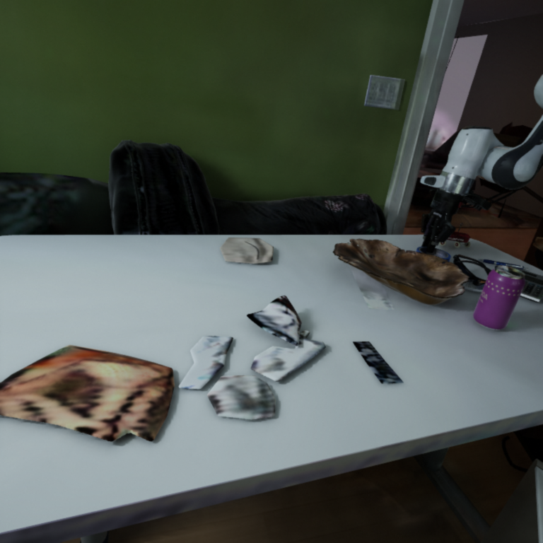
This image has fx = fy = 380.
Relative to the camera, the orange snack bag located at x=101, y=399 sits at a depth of 47.8 centimetres.
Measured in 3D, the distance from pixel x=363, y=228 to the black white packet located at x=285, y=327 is 108.3 centimetres.
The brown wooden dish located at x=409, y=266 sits 97.5 centimetres from the camera.
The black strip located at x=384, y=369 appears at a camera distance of 62.0 centimetres.
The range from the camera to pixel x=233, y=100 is 151.2 centimetres.
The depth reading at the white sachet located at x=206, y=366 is 57.0 centimetres.
